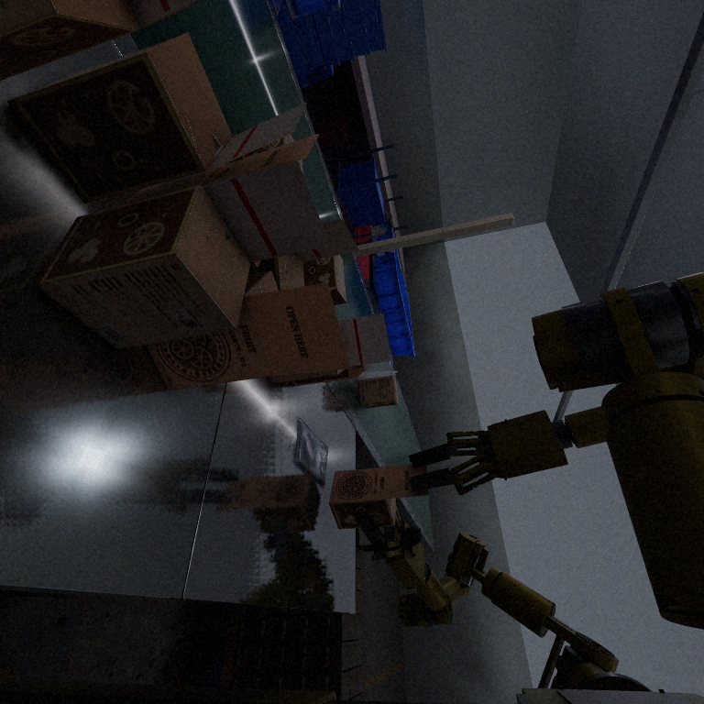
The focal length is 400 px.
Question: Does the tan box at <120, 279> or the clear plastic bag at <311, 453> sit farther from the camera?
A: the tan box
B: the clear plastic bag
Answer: B

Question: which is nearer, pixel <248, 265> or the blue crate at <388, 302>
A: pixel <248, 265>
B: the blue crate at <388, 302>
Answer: A

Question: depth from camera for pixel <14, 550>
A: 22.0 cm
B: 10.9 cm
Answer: A

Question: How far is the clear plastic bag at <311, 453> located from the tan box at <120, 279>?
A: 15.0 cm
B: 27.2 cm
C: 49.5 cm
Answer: C

